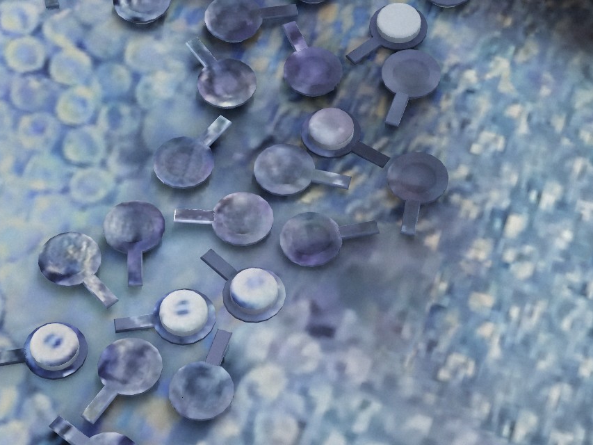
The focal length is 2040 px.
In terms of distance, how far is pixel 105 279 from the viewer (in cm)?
50.7

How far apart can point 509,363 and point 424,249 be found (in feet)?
0.12

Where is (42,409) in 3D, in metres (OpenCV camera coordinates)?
(-0.061, 0.045, 0.488)

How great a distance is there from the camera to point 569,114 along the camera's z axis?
533 millimetres

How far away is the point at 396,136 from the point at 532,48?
0.05m

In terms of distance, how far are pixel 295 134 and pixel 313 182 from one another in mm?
19

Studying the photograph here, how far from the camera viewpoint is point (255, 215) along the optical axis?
0.51 metres

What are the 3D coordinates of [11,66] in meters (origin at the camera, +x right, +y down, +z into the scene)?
(-0.076, -0.042, 0.543)

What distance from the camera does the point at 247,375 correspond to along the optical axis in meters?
0.49

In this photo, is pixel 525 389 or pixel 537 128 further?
pixel 537 128

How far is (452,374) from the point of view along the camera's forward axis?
49.2 cm

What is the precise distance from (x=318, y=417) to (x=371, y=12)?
123 mm

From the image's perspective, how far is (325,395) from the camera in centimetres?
48.9

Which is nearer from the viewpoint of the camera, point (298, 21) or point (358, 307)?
point (358, 307)

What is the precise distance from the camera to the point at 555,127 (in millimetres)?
531

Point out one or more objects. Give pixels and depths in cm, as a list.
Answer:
- round disc (241,25): 54.5 cm

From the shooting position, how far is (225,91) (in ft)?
1.75
